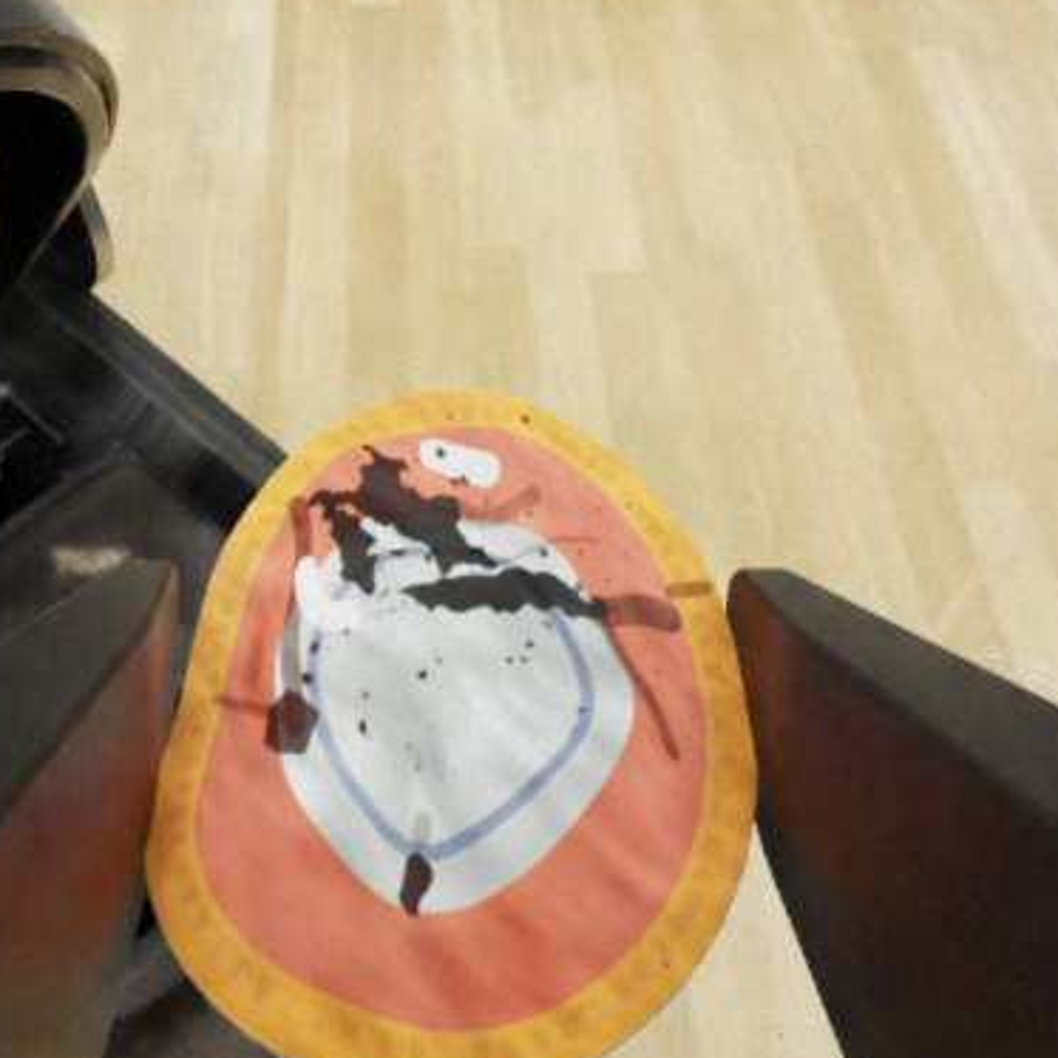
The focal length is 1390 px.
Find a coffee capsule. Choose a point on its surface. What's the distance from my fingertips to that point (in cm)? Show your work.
Where the fingertips would meet: pixel (431, 629), depth ≈ 11.0 cm
Coffee capsule: pixel (404, 787), depth ≈ 9.9 cm
Ahead = object depth - fingertip depth = 9.9 - 11.0 = -1.1 cm
Right of the fingertips ≈ -0.2 cm
Down from the fingertips ≈ 0.9 cm
Total distance = √(ahead² + right² + down²) = √((-1.1)² + (-0.2)² + 0.9²) = 1.4 cm
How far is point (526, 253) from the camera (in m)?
0.63
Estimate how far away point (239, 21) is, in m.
0.74
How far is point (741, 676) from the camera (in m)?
0.10
